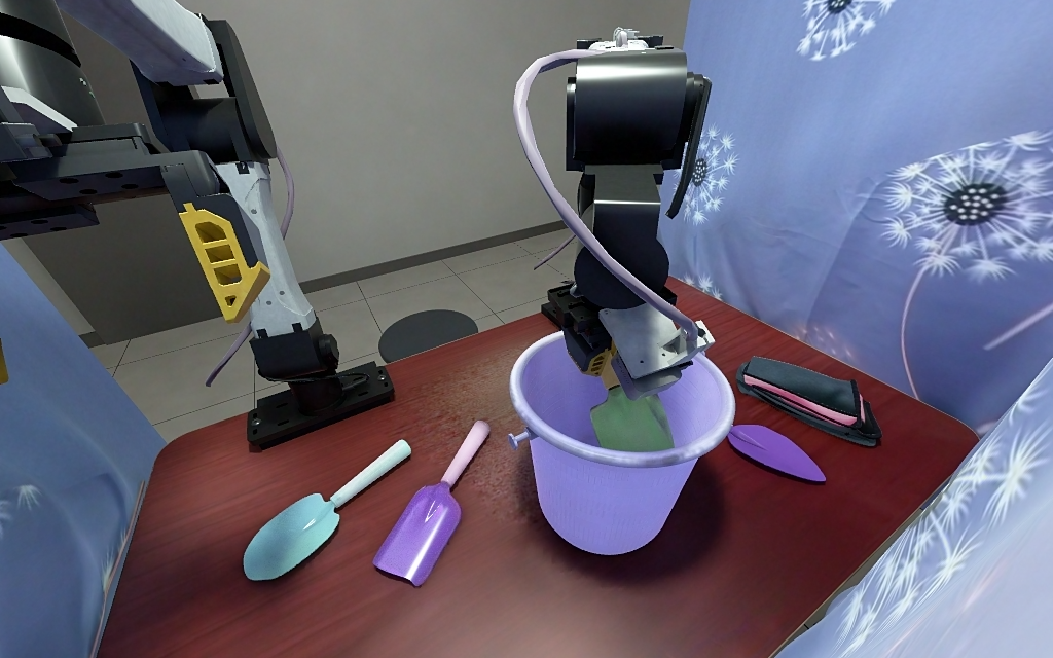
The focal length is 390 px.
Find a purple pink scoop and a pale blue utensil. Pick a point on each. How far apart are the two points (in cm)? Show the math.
Purple pink scoop: at (415, 555), depth ≈ 41.3 cm
Pale blue utensil: at (280, 534), depth ≈ 44.2 cm
Offset across the image ≈ 16.2 cm
Depth offset = 44.2 - 41.3 = 2.9 cm
Straight-line distance = √(offset across the image² + depth offset²) = √(16.2² + 2.9²) = 16.5 cm
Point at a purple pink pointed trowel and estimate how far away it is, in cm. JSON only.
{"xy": [771, 453], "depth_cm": 50.8}
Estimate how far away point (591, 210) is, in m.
0.263
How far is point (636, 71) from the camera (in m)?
0.239
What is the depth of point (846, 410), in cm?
53.8
